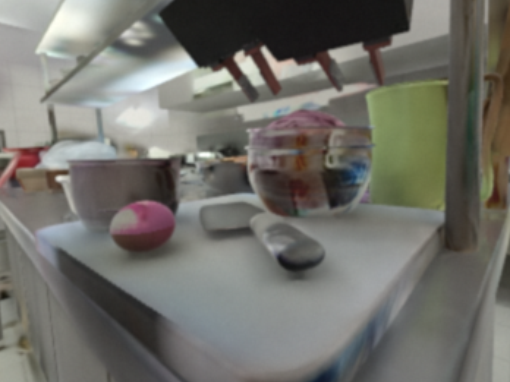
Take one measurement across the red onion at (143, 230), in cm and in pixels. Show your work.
Actual size ~ 4.3 cm
Edges: (136, 202), (149, 251)
Size in pixels = sqrt((149 - 136)**2 + (251 - 202)**2) = 51 px
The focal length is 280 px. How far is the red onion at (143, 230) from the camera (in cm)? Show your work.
Distance = focal length * actual size / size in pixels = 280 * 4.3 / 51 = 23.6 cm
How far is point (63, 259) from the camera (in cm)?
25.1
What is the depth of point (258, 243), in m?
0.256
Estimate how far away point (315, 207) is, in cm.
33.6
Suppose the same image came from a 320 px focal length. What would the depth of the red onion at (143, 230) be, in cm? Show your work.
Distance = focal length * actual size / size in pixels = 320 * 4.3 / 51 = 27.0 cm
